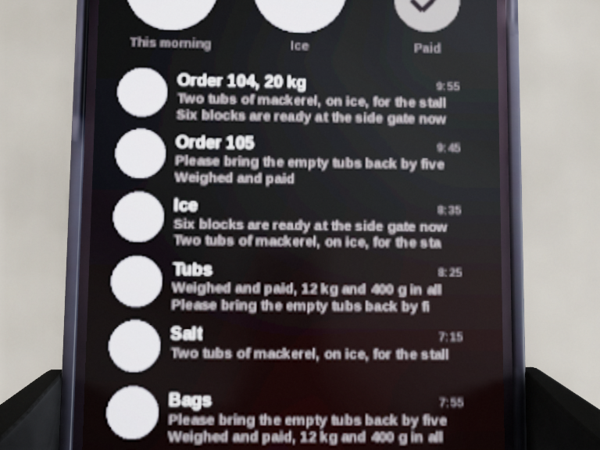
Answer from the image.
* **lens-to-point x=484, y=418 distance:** 10.3 cm
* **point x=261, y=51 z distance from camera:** 10.7 cm
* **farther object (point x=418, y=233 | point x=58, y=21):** Point x=58, y=21
